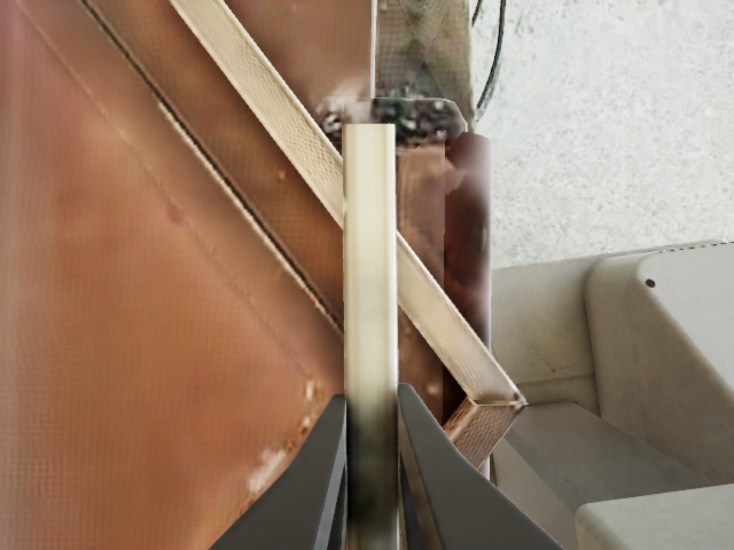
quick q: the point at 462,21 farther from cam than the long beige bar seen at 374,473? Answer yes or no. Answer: yes
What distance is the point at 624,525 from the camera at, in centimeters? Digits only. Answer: 29.4
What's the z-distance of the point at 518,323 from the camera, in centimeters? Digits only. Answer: 64.0
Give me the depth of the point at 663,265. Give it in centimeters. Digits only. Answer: 53.1
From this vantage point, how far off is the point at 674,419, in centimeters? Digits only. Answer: 50.1
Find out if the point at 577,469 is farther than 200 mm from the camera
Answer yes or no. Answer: yes
